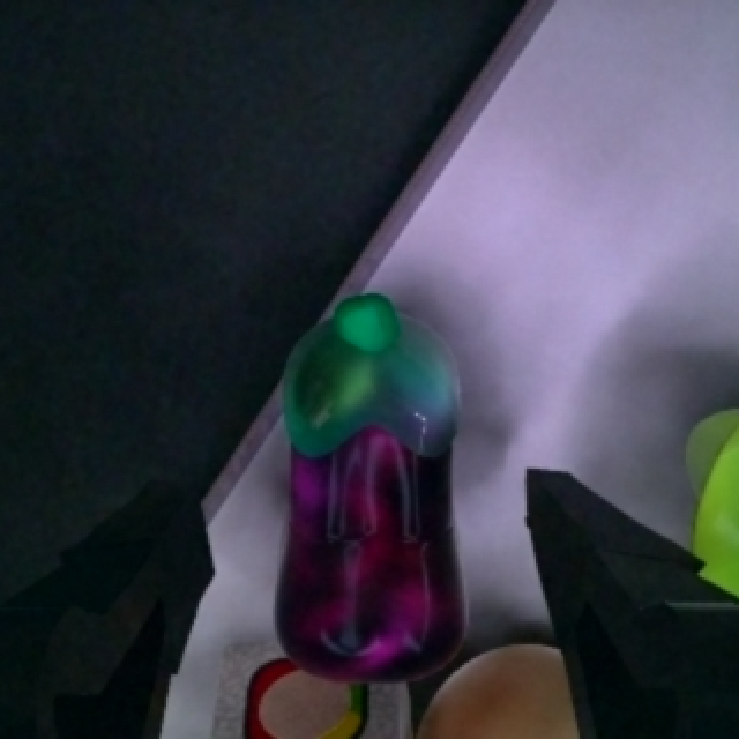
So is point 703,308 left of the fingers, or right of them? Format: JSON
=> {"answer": "right"}
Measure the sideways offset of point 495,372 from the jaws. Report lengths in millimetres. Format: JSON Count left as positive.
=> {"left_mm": -22}
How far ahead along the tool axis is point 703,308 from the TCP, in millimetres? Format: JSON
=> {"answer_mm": 8}
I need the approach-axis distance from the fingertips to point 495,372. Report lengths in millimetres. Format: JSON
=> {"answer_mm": 11}
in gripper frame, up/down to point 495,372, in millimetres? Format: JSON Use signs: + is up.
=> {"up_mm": 21}
